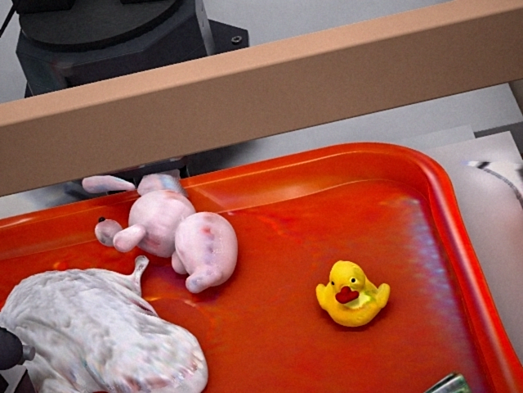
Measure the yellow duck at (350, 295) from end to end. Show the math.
Actual size ~ 2.8 cm
Endpoints: (329, 282), (377, 313)
Size in pixels = sqrt((377 - 329)**2 + (313 - 282)**2) = 57 px
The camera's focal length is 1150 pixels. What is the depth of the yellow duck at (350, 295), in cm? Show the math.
Distance from the camera = focal length * actual size / size in pixels = 1150 * 2.8 / 57 = 56.5 cm
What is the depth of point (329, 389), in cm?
53.0
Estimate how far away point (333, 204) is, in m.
0.633
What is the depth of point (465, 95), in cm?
70.9
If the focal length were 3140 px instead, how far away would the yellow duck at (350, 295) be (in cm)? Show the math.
Distance from the camera = focal length * actual size / size in pixels = 3140 * 2.8 / 57 = 154.2 cm
